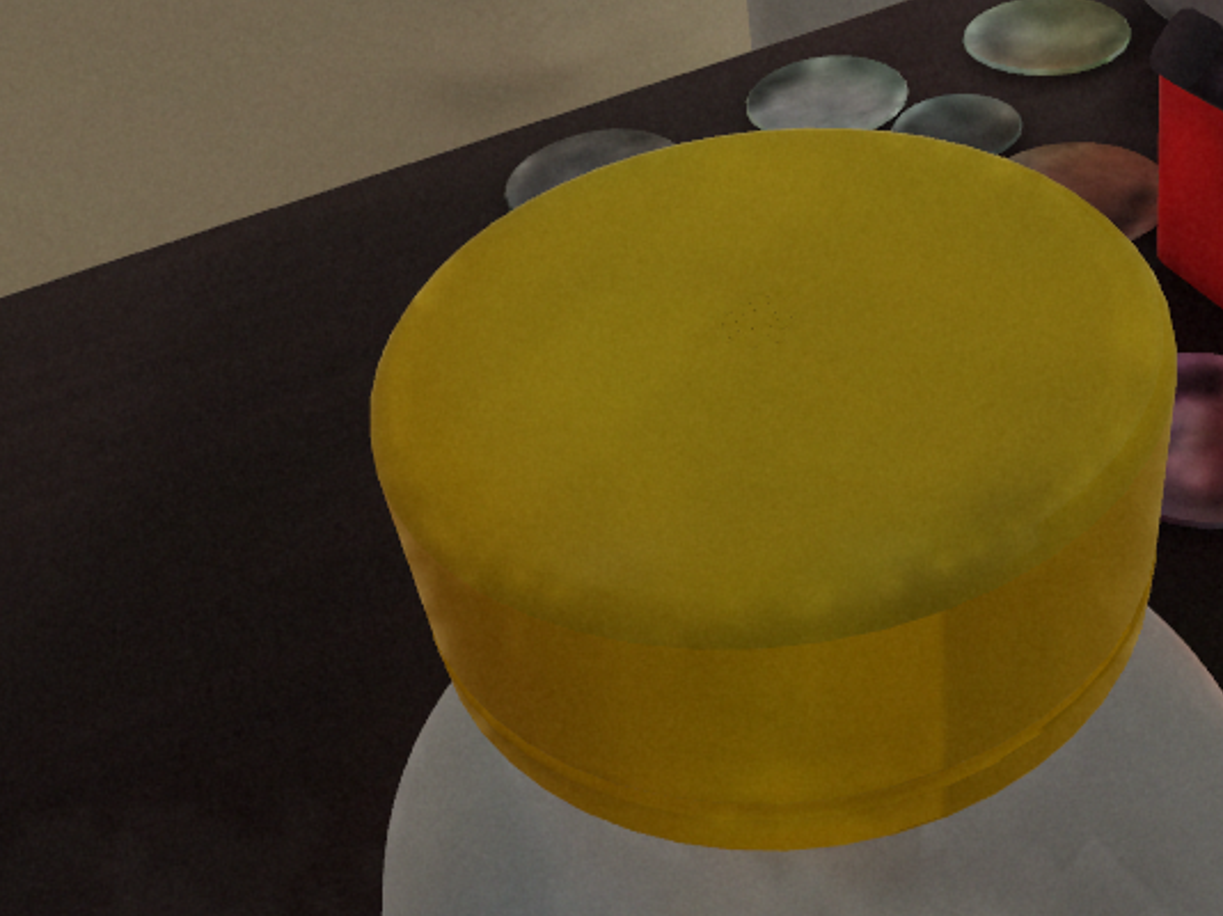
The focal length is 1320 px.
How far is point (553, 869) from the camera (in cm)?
7.9
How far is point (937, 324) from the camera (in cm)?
6.2
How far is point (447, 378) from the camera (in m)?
0.063
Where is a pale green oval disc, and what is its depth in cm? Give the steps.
Pixel: (1056, 21)
Opposite edges: (964, 35), (1129, 35)
Apparent span = 1129 - 964 = 165 px
Actual span ≈ 5.5 cm
Depth = focal length × actual span / apparent span = 1320 × 5.5 / 165 = 44.0 cm
